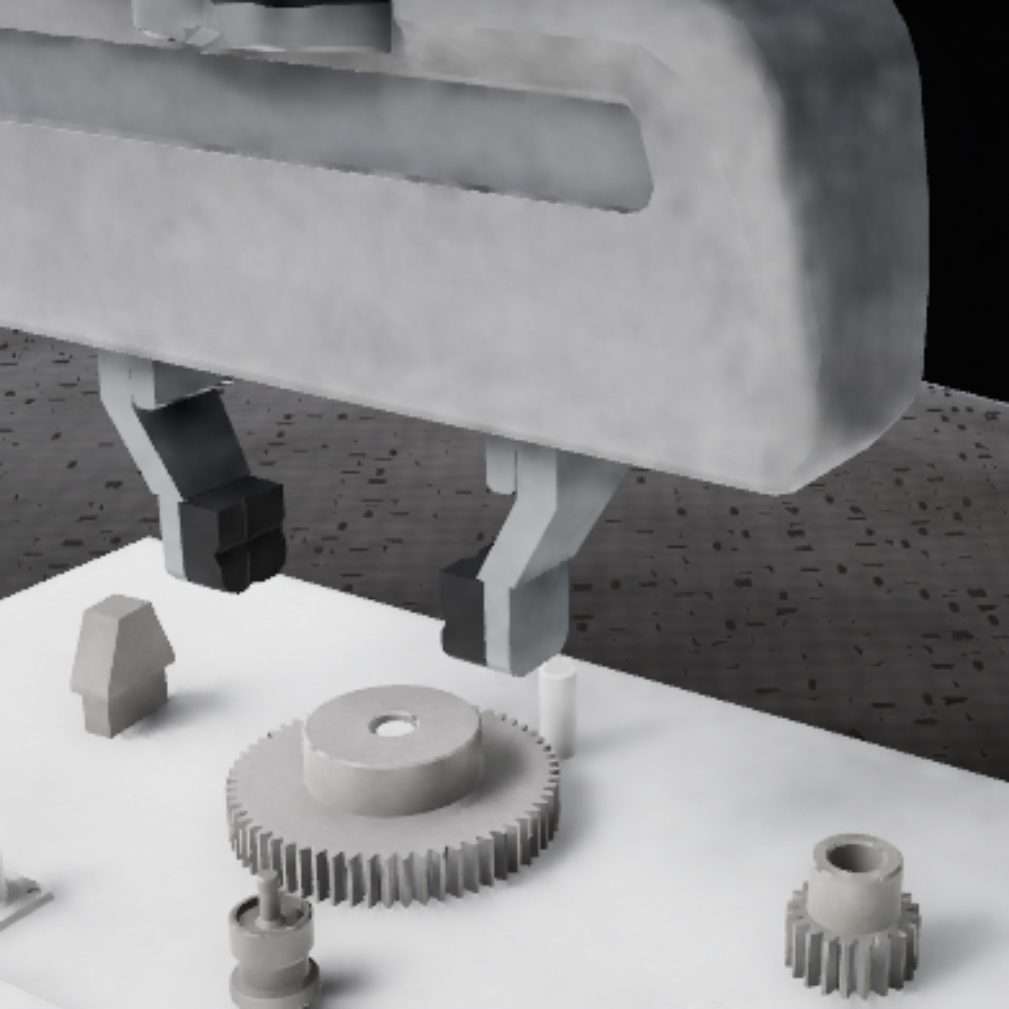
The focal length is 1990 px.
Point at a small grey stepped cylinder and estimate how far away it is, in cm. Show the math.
Location: (286, 922)
Endpoints: (229, 939), (313, 939)
Size in pixels = 313 − 229 = 84 px
Real size ≈ 1.3 cm
Depth = focal length × real size ÷ size in pixels = 1990 × 1.3 ÷ 84 = 30.8 cm
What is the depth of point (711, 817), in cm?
38.5
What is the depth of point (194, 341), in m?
0.335
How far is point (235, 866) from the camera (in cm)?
36.5
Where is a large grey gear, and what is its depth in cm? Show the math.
Location: (369, 814)
Endpoints: (226, 796), (558, 796)
Size in pixels = 558 − 226 = 332 px
Real size ≈ 6.1 cm
Depth = focal length × real size ÷ size in pixels = 1990 × 6.1 ÷ 332 = 36.6 cm
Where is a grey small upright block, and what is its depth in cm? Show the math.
Location: (137, 678)
Endpoints: (113, 738), (132, 597)
Size in pixels = √((132 − 113)² + (738 − 597)²) = 142 px
Real size ≈ 2.9 cm
Depth = focal length × real size ÷ size in pixels = 1990 × 2.9 ÷ 142 = 40.6 cm
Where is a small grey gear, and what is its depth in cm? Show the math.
Location: (830, 945)
Endpoints: (853, 833), (853, 990)
Size in pixels = 990 − 833 = 157 px
Real size ≈ 2.6 cm
Depth = focal length × real size ÷ size in pixels = 1990 × 2.6 ÷ 157 = 33.0 cm
